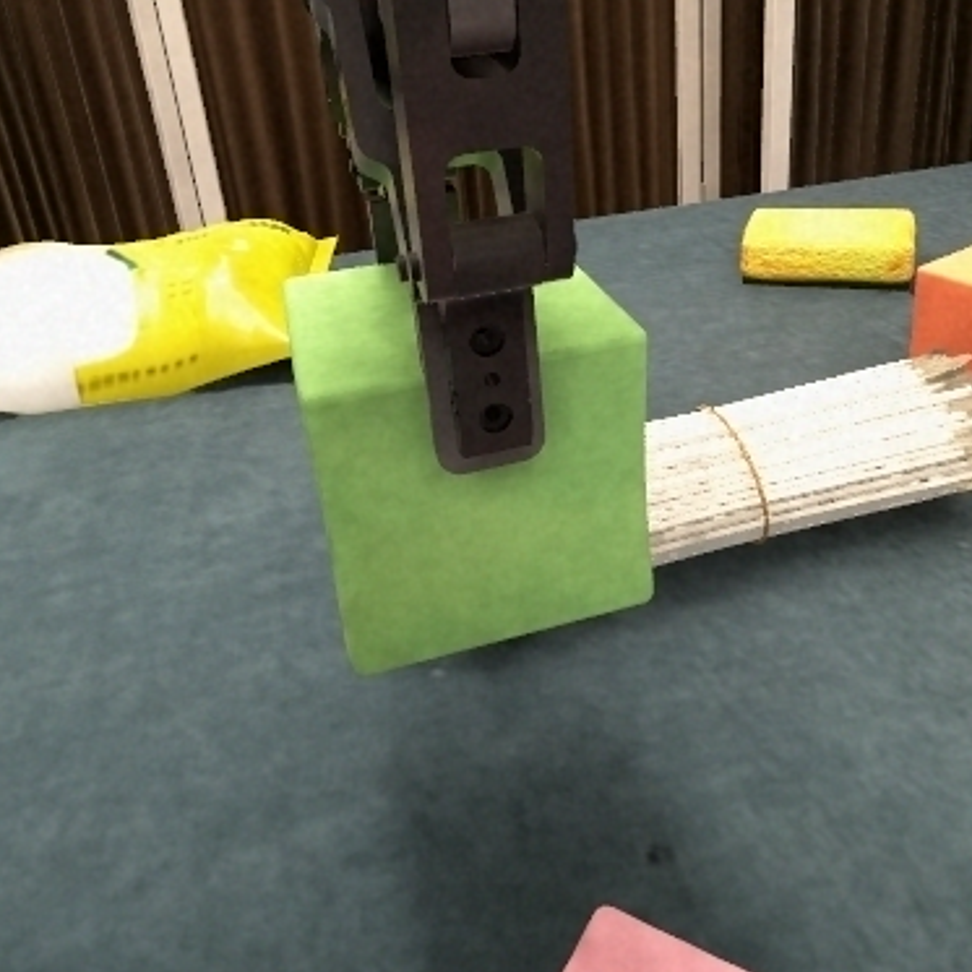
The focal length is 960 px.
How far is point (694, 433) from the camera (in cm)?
34.4
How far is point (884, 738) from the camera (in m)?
0.277
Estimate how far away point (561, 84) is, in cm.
13.8
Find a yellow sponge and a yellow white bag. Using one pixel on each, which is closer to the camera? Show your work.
Yellow sponge: at (889, 235), depth ≈ 57.0 cm
Yellow white bag: at (139, 314), depth ≈ 51.4 cm
Depths: 51.4 < 57.0
Closer: yellow white bag
